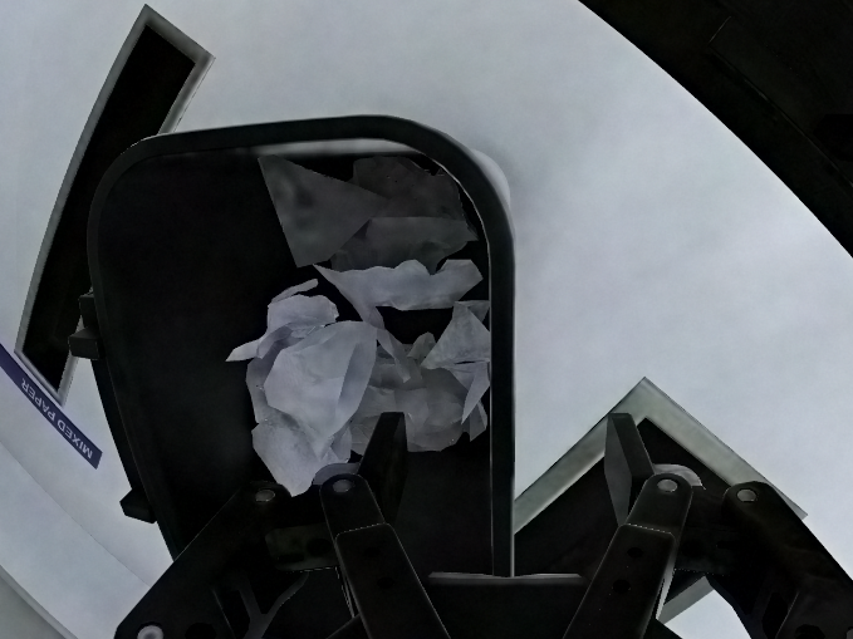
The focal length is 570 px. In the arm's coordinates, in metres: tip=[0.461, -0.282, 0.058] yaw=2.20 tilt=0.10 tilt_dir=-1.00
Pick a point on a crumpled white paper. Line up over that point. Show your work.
Crumpled white paper: at (454, 275)
Spot straight below the gripper: (529, 300)
Gap right in the picture ≈ -0.025 m
Gap up in the picture ≈ 0.033 m
Picture right, in the arm's axes = (cos(yaw), sin(yaw)) = (cos(2.20), sin(2.20)) = (-0.589, 0.808)
Picture up, in the arm's axes = (-sin(yaw), cos(yaw)) = (-0.808, -0.589)
Move = gap right × picture right + gap up × picture up = -0.025 × (-0.589, 0.808) + 0.033 × (-0.808, -0.589) = (-0.012, -0.040) m
New position = tip + move = (0.461, -0.282) + (-0.012, -0.040) = (0.449, -0.322) m
Distance to move = √((-0.012)² + (-0.040)²) = 0.042 m
Lined up already (within 0.02 m)? 0.042 ≥ 0.02, so no
